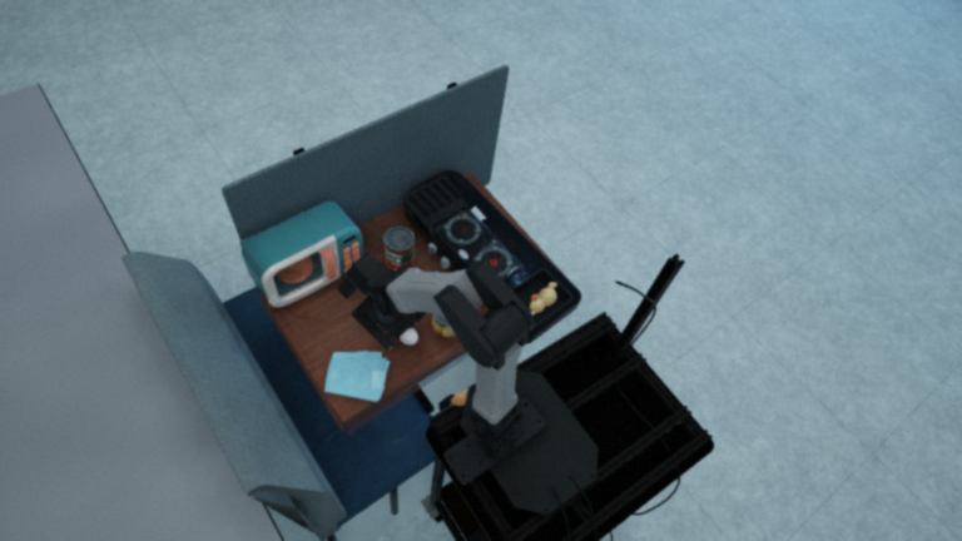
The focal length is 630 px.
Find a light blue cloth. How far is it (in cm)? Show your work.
Pixel: (345, 366)
Edges: (328, 367), (385, 378)
Apparent size = √((385 − 328)² + (378 − 367)²) = 58 px
Physical size ≈ 11.9 cm
Depth = focal length × physical size / apparent size = 630 × 11.9 / 58 = 129.3 cm
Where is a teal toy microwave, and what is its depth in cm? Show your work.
Pixel: (305, 247)
Edges: (251, 278), (358, 229)
Apparent size = √((358 − 251)² + (278 − 229)²) = 118 px
Physical size ≈ 23.7 cm
Depth = focal length × physical size / apparent size = 630 × 23.7 / 118 = 126.5 cm
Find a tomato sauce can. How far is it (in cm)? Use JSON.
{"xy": [396, 238], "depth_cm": 136.9}
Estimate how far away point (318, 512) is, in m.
1.180
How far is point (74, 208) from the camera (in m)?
1.381
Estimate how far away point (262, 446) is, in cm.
108.0
